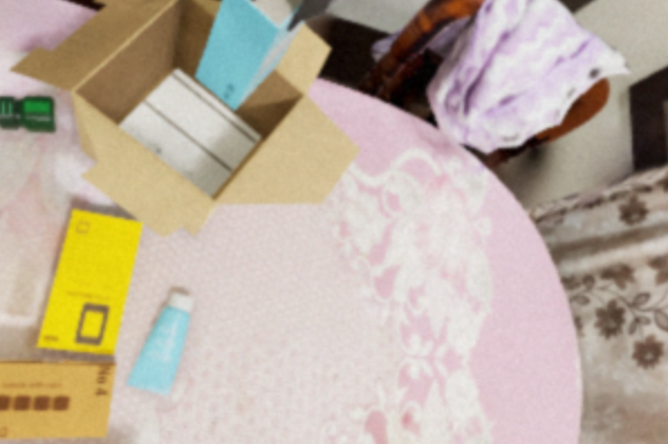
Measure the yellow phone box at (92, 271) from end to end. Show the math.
Actual size ≈ 16.9 cm
Edges: (75, 349), (106, 215)
Apparent size = √((106 − 75)² + (349 − 215)²) = 138 px
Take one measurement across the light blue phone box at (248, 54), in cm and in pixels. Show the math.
Actual size ≈ 8.3 cm
Edges: (208, 36), (275, 66)
Apparent size = √((275 − 208)² + (66 − 36)²) = 73 px
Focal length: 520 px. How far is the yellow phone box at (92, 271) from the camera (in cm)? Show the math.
Distance = focal length × actual size ÷ apparent size = 520 × 16.9 ÷ 138 = 63.7 cm
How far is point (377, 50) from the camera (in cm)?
108.3
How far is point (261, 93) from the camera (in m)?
0.730
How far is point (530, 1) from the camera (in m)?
0.793
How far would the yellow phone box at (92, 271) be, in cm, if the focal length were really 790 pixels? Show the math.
Distance = focal length × actual size ÷ apparent size = 790 × 16.9 ÷ 138 = 96.7 cm
